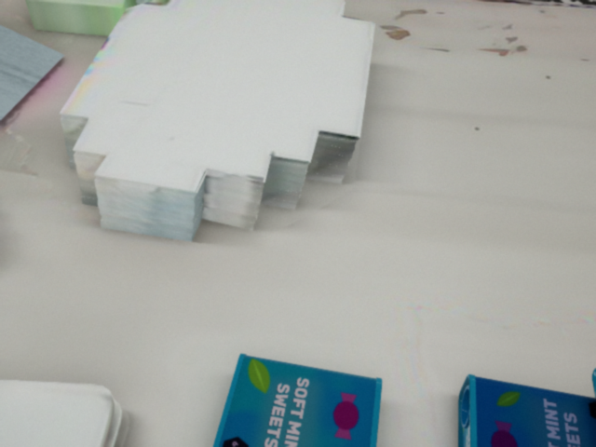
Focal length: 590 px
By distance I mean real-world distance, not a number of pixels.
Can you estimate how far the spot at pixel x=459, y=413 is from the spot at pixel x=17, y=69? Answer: about 61.1 cm
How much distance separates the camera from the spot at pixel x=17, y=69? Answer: about 69.0 cm
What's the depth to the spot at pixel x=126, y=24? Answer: about 64.1 cm
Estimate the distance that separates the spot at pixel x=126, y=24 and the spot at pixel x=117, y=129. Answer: about 18.4 cm
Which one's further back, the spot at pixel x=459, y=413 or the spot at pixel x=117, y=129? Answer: the spot at pixel x=117, y=129
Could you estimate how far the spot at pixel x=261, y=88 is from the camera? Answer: about 57.4 cm
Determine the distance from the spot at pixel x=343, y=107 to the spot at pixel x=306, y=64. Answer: about 7.9 cm
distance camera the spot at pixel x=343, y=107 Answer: about 56.1 cm
